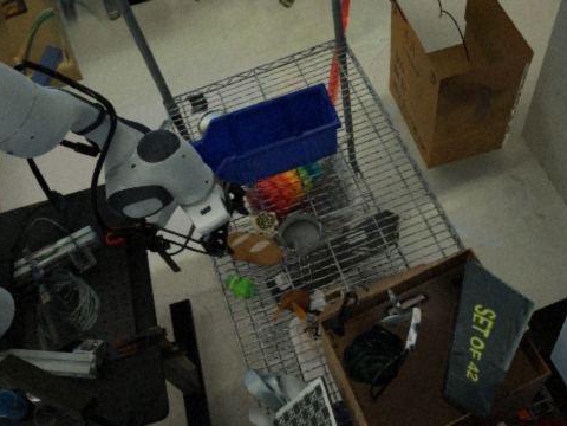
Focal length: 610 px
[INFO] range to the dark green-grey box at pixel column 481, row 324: 98 centimeters
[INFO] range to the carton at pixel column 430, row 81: 195 centimeters
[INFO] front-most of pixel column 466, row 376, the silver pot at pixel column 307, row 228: pixel column 466, row 376
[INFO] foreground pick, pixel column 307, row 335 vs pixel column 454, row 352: pixel column 454, row 352
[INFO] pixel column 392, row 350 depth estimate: 100 centimeters
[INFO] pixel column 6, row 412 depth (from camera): 123 centimeters
